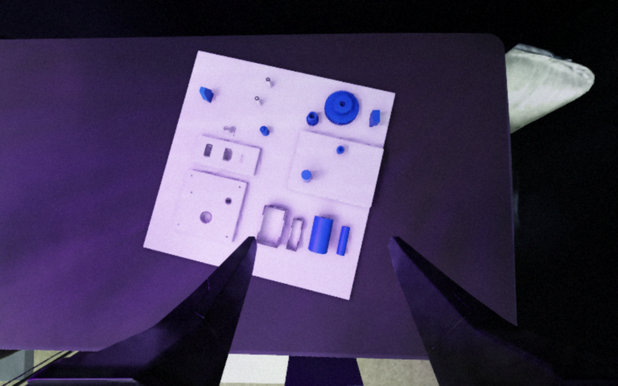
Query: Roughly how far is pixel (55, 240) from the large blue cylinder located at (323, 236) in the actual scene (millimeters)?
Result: 501mm
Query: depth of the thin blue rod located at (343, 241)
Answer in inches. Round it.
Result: 12in
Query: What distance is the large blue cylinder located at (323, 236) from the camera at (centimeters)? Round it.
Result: 29cm
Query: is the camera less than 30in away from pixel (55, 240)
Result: yes
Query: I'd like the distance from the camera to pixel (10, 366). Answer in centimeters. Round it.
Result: 88cm
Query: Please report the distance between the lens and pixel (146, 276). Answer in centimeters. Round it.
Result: 33cm
